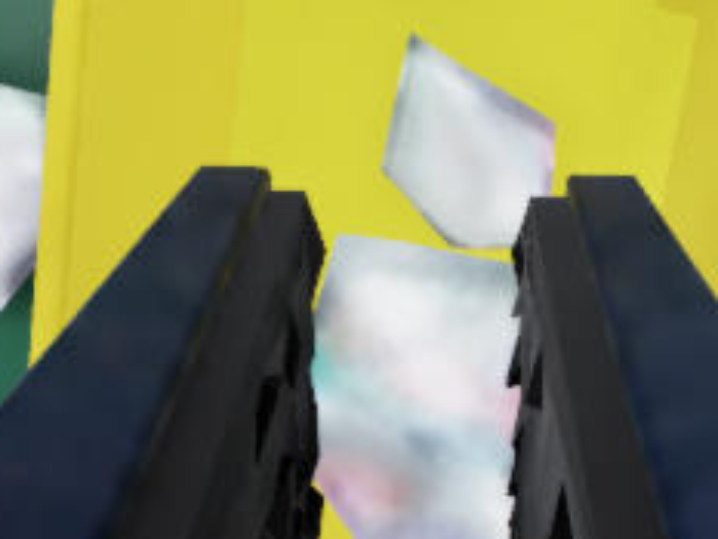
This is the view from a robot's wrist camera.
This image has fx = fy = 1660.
* **lens-to-pixel x=602, y=364 distance:** 6.0 cm.
* **proximity winner pixel x=460, y=411 vs pixel x=198, y=81:** Pixel x=460, y=411.
* **pixel x=266, y=90 camera distance:** 15.9 cm.
* **pixel x=482, y=124 camera range:** 15.6 cm.
* **pixel x=371, y=44 depth value:** 15.9 cm.
